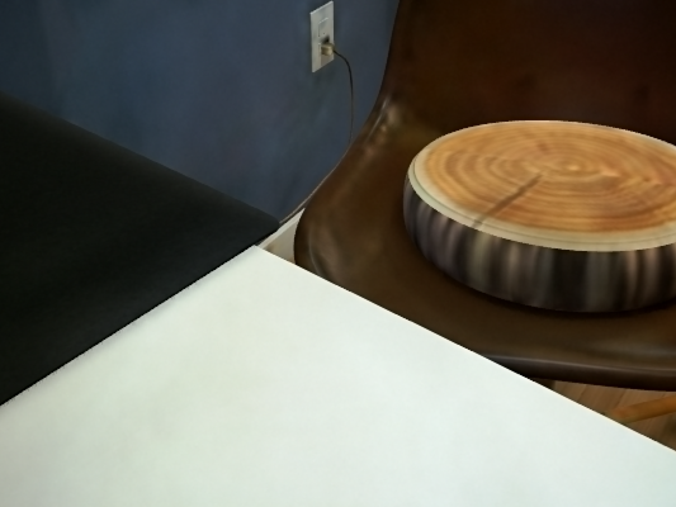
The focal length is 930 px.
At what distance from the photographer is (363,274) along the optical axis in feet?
3.227

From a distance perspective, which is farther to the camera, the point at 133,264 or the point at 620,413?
the point at 620,413

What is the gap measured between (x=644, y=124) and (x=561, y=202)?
30.9 centimetres

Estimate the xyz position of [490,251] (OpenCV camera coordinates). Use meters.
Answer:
(0.151, -0.002, 0.915)

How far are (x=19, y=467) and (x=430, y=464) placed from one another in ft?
0.597

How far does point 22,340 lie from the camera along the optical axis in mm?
481

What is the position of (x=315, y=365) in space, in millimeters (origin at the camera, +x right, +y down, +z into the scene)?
(-11, 56, 467)

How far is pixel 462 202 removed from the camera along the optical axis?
956mm

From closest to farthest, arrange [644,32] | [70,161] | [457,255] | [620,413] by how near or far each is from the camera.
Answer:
1. [70,161]
2. [457,255]
3. [644,32]
4. [620,413]

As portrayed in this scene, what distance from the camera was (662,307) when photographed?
36.71 inches

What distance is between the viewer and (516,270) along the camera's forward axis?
0.906m

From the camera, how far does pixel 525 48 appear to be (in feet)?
3.951

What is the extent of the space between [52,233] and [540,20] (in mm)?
815

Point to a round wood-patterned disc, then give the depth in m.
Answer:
(648, 205), 0.936 m

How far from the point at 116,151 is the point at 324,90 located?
116.6 centimetres

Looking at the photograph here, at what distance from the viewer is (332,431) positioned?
0.429m

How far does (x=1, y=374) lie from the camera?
1.511 feet
